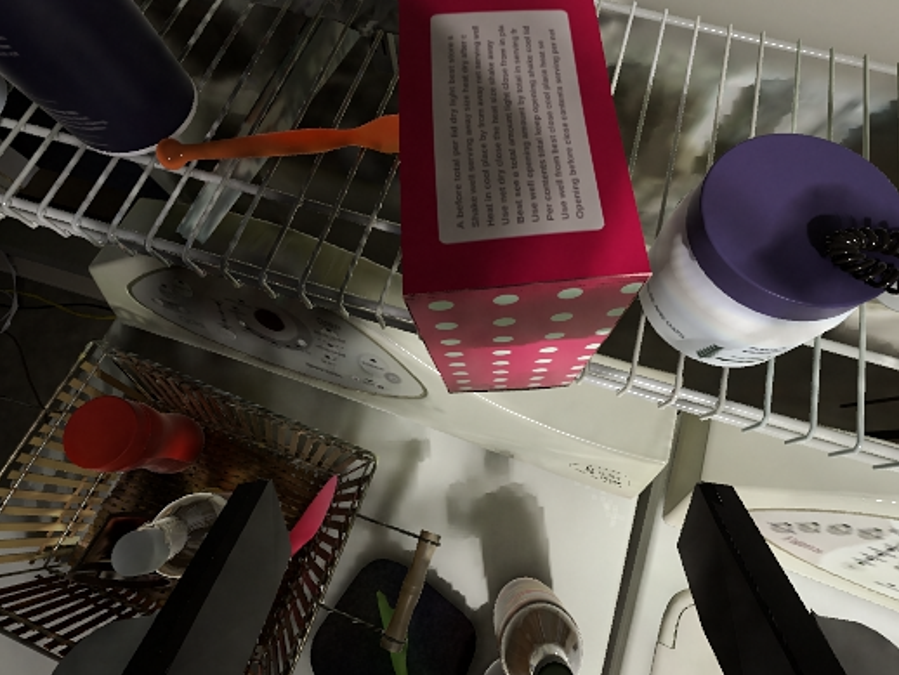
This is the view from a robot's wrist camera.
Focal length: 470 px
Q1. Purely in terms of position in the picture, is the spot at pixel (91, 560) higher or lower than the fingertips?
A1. Lower.

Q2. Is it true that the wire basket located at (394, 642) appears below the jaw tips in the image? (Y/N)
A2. Y.

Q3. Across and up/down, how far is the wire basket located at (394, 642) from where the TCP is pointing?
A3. Left 71 millimeters / down 332 millimeters.

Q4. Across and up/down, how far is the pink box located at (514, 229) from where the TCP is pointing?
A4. Right 9 millimeters / up 44 millimeters.

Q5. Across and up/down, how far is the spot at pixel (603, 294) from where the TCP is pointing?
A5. Right 34 millimeters / up 26 millimeters.

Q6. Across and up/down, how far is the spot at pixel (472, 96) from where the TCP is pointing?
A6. Left 3 millimeters / up 74 millimeters.

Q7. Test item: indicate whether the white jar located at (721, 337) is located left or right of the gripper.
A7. Right.

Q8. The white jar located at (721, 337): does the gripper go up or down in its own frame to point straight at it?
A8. Down.

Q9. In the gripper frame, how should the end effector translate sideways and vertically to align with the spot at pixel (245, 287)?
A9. Left 236 millimeters / down 113 millimeters.

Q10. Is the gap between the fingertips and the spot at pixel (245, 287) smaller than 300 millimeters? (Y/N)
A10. N.

